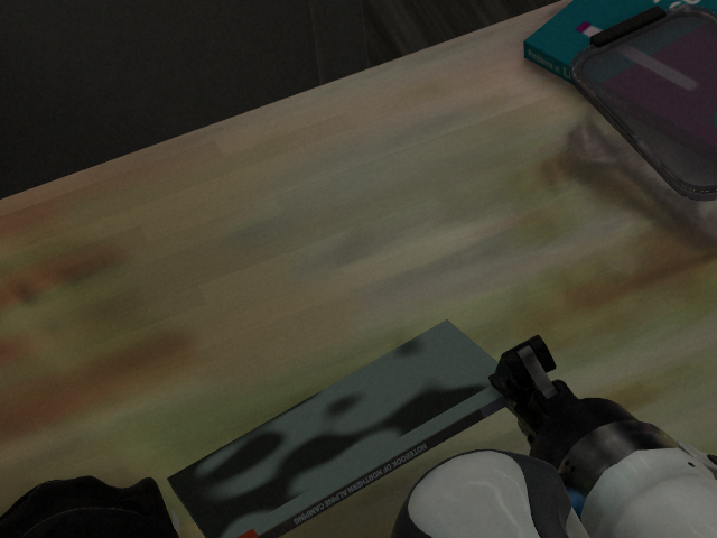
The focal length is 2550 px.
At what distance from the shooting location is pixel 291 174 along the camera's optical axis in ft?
6.873

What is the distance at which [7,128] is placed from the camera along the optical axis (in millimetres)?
3114

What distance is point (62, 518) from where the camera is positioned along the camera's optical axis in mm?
1825

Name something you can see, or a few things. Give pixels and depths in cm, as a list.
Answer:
- thin book [269, 489]: 167.3 cm

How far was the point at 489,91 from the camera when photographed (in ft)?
7.025

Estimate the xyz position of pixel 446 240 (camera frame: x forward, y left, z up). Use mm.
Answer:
(2031, -70, 23)

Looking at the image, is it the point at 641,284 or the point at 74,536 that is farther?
the point at 641,284

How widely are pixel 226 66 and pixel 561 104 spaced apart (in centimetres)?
106.6

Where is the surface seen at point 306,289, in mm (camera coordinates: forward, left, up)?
(2008, 41, -16)

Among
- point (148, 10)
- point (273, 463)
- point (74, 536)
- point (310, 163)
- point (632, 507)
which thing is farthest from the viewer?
point (148, 10)

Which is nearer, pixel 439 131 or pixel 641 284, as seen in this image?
pixel 641 284

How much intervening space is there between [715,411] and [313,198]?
0.388m

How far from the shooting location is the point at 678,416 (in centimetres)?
189.2

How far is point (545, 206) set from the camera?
6.714 feet

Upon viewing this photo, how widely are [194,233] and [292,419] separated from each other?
0.345m

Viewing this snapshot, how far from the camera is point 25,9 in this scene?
9.805 ft

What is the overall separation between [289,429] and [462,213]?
36.9cm

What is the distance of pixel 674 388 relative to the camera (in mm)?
1910
